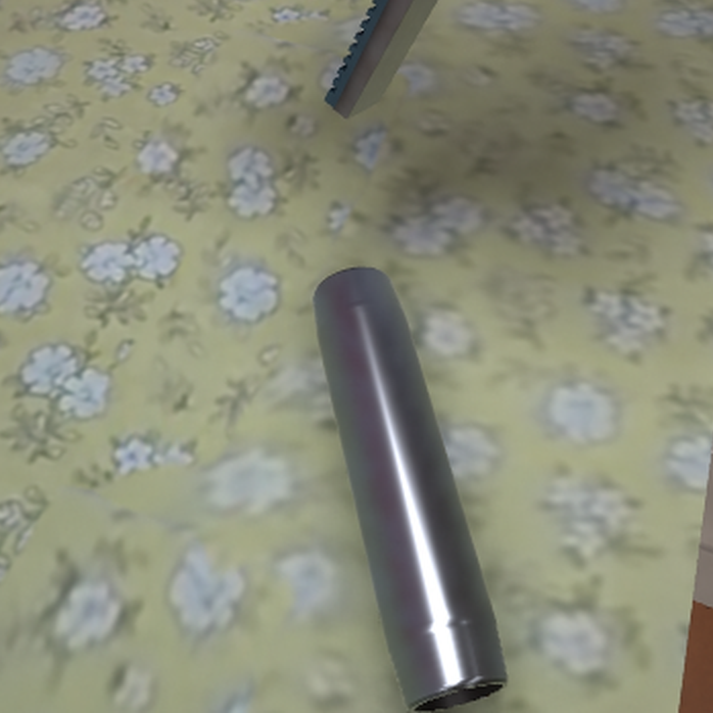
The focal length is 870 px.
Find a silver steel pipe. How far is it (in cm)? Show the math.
Location: (372, 383)
Edges: (350, 267), (459, 704)
Size in the image = √((459 - 350)² + (704 - 267)²) = 450 px
Physical size ≈ 14.1 cm
Depth = focal length · physical size / size in the image = 870 · 14.1 / 450 = 27.3 cm
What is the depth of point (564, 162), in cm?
37.3
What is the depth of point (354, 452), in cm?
27.0
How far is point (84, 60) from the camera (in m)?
0.40
